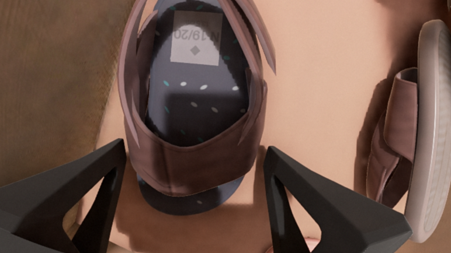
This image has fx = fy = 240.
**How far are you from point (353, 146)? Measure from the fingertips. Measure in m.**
0.102 m

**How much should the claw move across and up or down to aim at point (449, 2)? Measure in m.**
Right 0.181 m and up 0.096 m

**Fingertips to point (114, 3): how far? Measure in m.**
0.082 m

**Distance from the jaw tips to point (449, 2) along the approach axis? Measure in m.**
0.026 m

